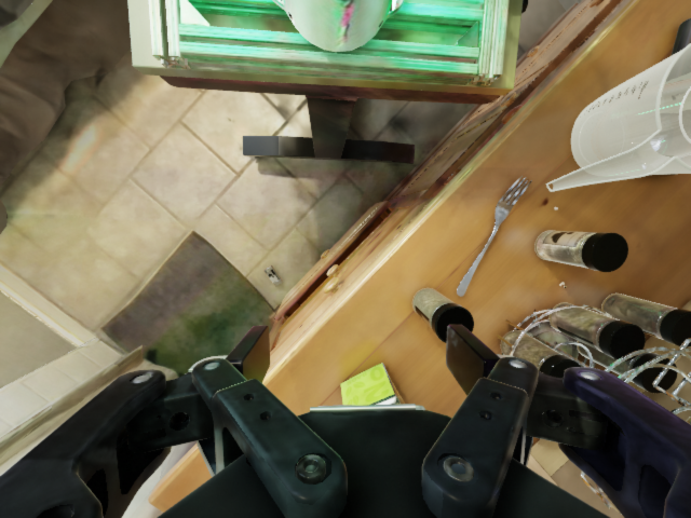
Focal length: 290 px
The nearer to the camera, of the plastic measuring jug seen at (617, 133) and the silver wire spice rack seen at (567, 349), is the plastic measuring jug.
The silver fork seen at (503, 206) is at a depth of 40 centimetres.
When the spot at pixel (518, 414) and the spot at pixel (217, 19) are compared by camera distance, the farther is the spot at pixel (217, 19).
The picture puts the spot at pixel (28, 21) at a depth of 78 centimetres.
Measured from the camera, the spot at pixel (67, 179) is 116 centimetres away.
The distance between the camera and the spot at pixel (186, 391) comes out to 9 centimetres.
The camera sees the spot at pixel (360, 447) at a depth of 6 centimetres.
